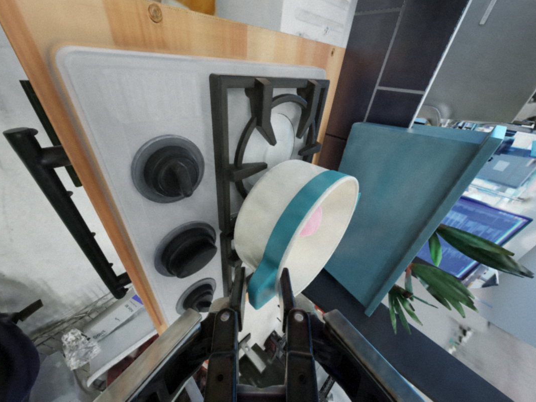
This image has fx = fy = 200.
Compute the up-down displacement of the black bar handle located at [27, 144] from the gripper's pointing axis in the gripper's frame. [meters] Positive means up.
=> 0.095
Compute the up-down displacement of the teal planter box located at [410, 180] from the gripper's pointing axis in the gripper's frame. [meters] Use signs: + is up.
=> 0.055
How far left or right of the fingertips is the black bar handle located at [27, 144], in meters? Use signs: + is right.
=> -0.161
Test item: indicate whether the teal planter box located at [410, 180] is located left or right of the gripper.
=> right
